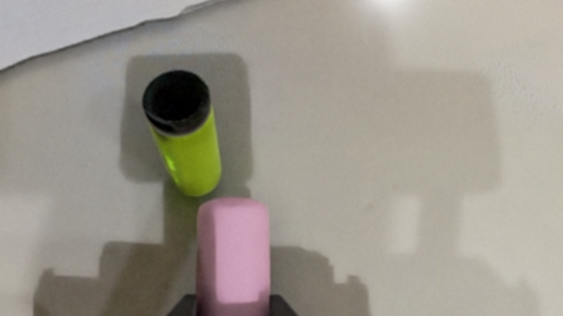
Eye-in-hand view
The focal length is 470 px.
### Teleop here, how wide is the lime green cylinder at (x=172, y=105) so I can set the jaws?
16mm

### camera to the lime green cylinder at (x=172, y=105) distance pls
131mm

